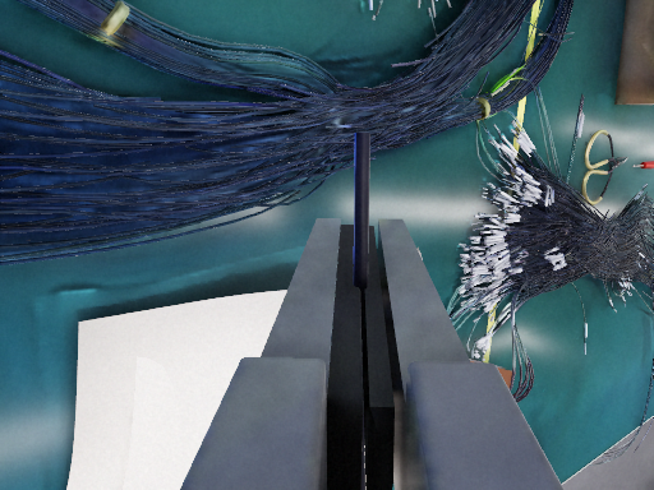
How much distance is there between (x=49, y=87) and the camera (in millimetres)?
178

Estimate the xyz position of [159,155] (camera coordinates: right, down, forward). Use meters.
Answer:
(-0.075, -0.040, 0.214)

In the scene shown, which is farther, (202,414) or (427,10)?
(427,10)

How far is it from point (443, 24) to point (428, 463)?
14.97 inches

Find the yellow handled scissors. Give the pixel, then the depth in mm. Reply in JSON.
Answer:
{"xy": [615, 163], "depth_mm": 582}

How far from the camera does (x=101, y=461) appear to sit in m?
0.24

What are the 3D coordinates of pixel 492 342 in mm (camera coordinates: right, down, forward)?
(164, 97, 480)

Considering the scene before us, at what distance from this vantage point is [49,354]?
0.22 meters

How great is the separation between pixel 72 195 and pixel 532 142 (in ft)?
1.34

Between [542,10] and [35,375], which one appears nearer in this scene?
[35,375]

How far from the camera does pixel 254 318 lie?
0.26m

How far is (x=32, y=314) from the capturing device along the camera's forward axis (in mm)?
217

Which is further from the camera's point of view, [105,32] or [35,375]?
[35,375]

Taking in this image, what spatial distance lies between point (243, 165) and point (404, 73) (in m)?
0.15

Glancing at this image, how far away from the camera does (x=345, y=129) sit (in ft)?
0.92

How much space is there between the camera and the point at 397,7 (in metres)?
0.32

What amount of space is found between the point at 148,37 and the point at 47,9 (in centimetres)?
3.9

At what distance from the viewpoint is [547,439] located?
1.993ft
